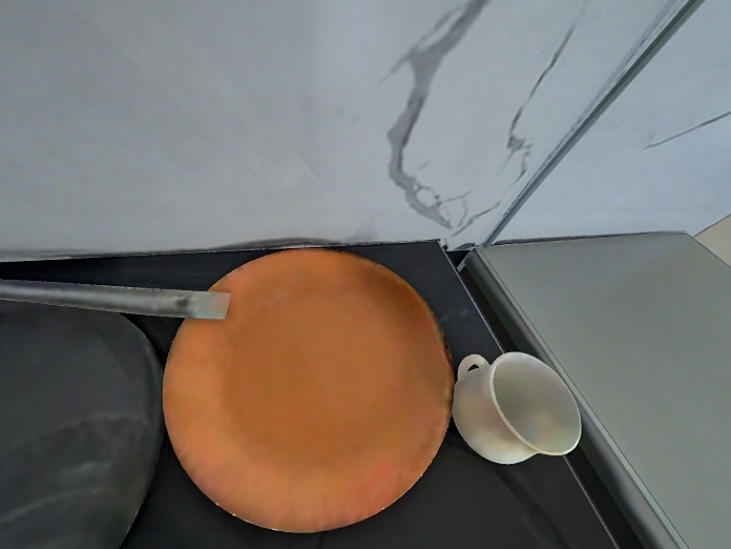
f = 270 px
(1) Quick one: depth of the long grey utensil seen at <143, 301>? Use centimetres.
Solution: 19.6 cm
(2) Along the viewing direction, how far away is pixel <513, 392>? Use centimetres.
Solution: 23.2 cm
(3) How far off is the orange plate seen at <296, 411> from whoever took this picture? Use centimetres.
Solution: 19.4 cm
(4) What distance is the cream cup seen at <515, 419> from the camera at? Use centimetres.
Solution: 22.5 cm
